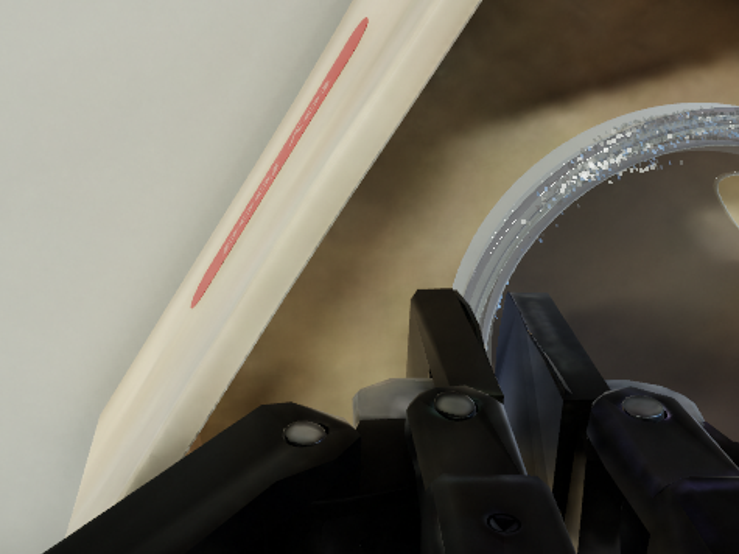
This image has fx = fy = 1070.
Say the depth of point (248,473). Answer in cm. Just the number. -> 11.1
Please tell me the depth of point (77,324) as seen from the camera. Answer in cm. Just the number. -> 19.7
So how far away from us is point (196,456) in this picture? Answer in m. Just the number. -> 0.114
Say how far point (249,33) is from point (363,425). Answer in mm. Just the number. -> 81
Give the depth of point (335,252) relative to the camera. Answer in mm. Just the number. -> 191
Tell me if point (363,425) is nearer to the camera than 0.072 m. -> No.
